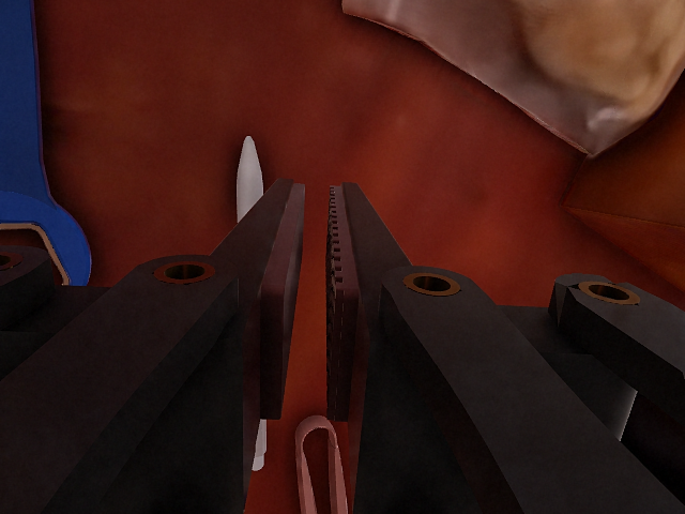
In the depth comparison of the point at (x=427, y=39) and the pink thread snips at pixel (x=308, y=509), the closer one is the point at (x=427, y=39).
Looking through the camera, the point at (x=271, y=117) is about 17.6 cm away.
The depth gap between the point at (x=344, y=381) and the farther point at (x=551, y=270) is 18.3 cm.
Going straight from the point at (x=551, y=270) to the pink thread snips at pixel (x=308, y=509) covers 17.3 cm.
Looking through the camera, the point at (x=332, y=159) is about 18.8 cm away.
